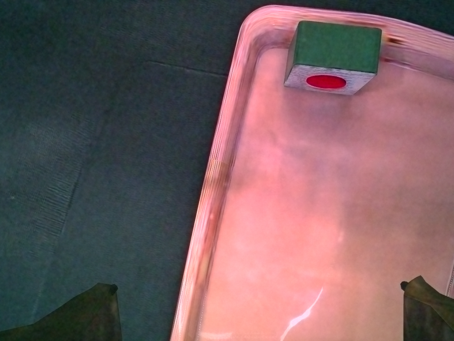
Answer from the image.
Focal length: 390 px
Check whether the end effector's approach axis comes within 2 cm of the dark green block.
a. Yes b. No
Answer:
b.
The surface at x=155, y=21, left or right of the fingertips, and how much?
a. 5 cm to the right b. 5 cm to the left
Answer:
b.
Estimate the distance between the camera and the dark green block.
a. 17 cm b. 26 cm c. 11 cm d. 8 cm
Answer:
a.
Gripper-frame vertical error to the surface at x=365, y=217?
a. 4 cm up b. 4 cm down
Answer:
b.
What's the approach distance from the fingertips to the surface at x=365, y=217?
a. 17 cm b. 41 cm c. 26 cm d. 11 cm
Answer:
d.
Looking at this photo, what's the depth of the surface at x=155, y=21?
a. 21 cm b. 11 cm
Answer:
a.
